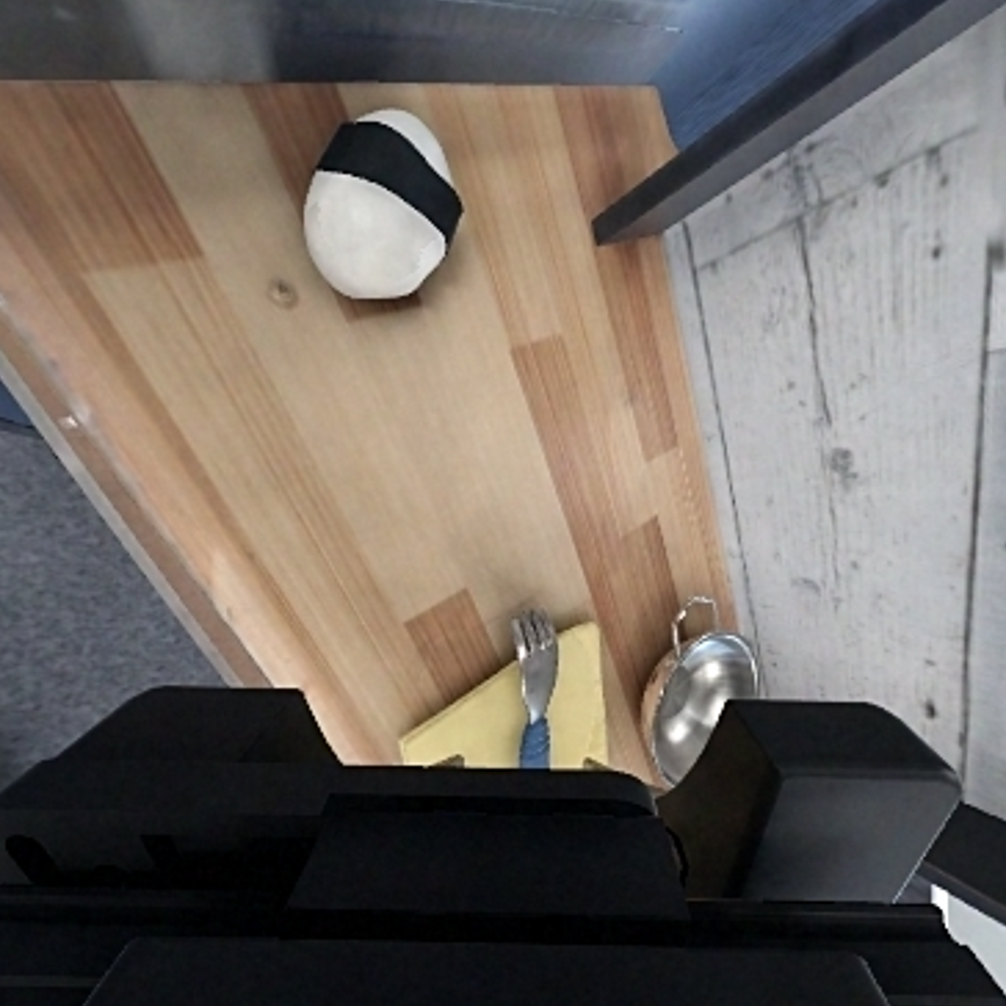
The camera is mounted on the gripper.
[INFO] the white oval toy aperture needed: 1.8 in
[INFO] the white oval toy or the blue handled fork farther away: The blue handled fork
